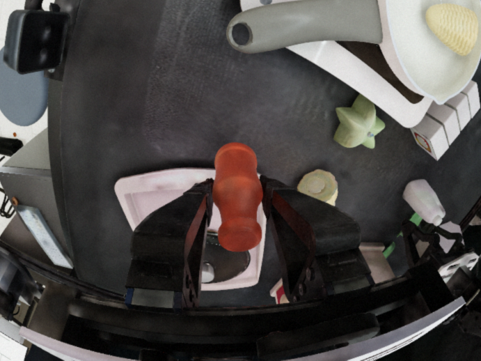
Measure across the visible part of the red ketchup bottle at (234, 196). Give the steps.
Physical size ≈ 2.8 cm
Edges: (212, 196), (262, 196)
Apparent size = 262 - 212 = 50 px
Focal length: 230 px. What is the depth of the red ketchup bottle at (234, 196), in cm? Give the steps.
Distance from the camera = focal length * physical size / apparent size = 230 * 2.8 / 50 = 12.9 cm
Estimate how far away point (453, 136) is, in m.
0.158
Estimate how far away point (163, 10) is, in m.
0.135
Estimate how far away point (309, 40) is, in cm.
9.0
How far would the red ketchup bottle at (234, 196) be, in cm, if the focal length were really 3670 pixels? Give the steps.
Distance from the camera = focal length * physical size / apparent size = 3670 * 2.8 / 50 = 205.5 cm
